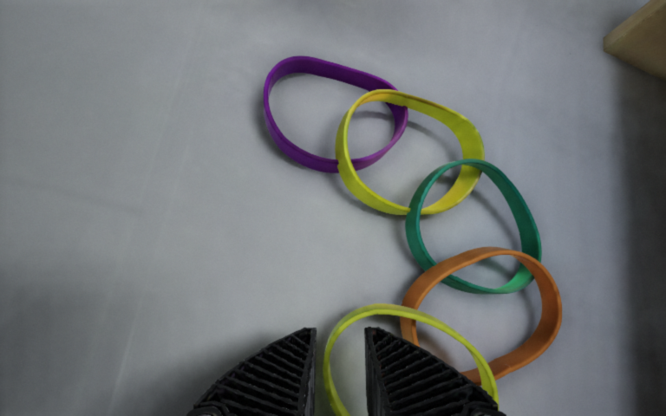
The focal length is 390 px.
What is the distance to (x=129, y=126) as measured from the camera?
0.172 m

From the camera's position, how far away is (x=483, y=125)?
0.229 metres

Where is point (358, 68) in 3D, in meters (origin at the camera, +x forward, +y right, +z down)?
(0.217, 0.014, -0.077)

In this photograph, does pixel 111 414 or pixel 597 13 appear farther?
pixel 597 13

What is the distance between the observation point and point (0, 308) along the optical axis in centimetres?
13.9

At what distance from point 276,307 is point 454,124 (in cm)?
12.6

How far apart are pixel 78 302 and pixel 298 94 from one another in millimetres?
133

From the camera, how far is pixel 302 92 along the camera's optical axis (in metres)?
0.202

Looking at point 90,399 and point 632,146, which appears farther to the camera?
point 632,146

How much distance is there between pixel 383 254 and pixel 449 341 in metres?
0.050

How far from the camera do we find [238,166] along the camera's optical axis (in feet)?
0.589

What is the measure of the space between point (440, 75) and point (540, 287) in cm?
13.0

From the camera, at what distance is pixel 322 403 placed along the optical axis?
15.8 centimetres

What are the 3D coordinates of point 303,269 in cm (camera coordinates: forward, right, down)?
(17.3, -1.3, 2.7)

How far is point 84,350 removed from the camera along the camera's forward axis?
14.2 cm

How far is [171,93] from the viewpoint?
18.2cm

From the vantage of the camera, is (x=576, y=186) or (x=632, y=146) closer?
(x=576, y=186)
